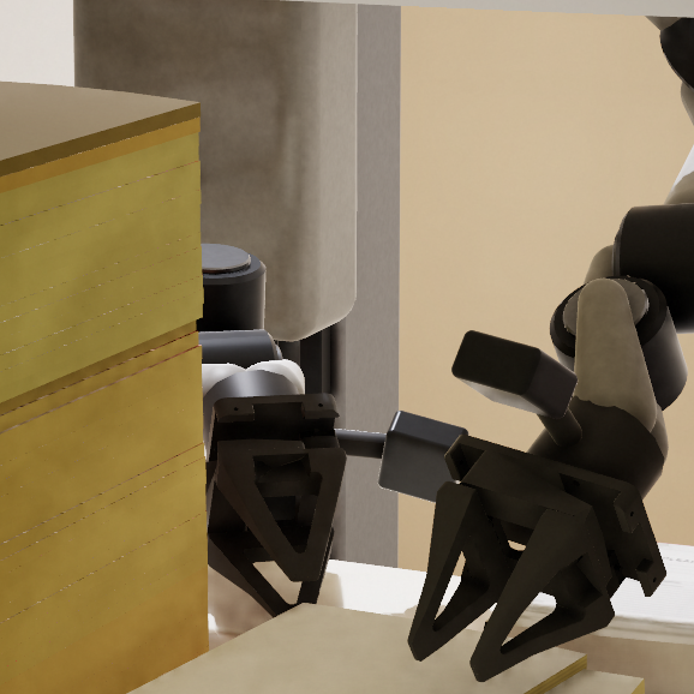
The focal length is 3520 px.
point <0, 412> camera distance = 5.2 ft
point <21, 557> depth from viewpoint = 5.3 ft
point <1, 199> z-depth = 5.1 ft
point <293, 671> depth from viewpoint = 5.5 ft
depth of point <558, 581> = 5.2 ft
